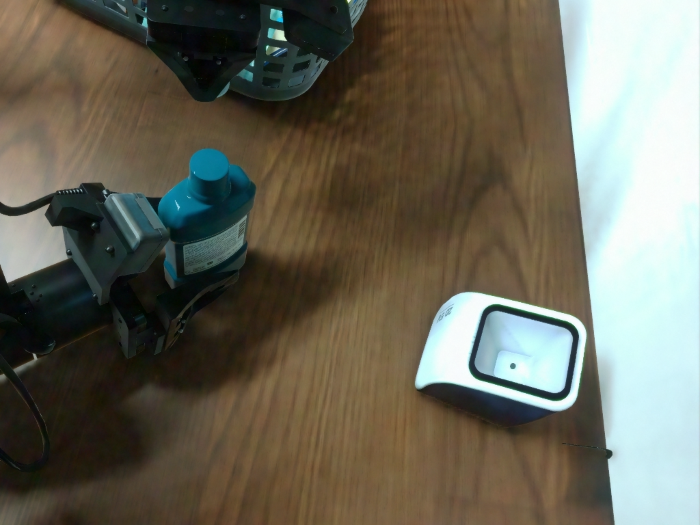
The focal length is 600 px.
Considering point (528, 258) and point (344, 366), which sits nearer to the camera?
point (344, 366)

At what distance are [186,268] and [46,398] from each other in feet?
0.478

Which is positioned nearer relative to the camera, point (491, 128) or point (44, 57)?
point (44, 57)

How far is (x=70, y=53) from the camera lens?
61.9 centimetres

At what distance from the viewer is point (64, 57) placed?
61.5 cm

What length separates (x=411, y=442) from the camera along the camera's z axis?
516mm

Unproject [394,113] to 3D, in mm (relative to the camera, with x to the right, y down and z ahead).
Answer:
(51, -169, 681)

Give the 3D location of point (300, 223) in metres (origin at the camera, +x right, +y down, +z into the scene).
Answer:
(-0.048, -0.038, 0.589)

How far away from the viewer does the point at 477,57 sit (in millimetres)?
753

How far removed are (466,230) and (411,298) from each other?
0.106m

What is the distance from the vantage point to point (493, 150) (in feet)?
2.262

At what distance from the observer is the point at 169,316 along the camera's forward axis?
1.386ft

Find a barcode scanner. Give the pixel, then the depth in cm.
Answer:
[539,365], 51.6 cm

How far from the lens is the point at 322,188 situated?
0.614 m

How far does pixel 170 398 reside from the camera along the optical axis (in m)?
0.489

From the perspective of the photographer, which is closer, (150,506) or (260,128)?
(150,506)

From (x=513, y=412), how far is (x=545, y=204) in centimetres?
27.1

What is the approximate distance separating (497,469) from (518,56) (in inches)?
20.28
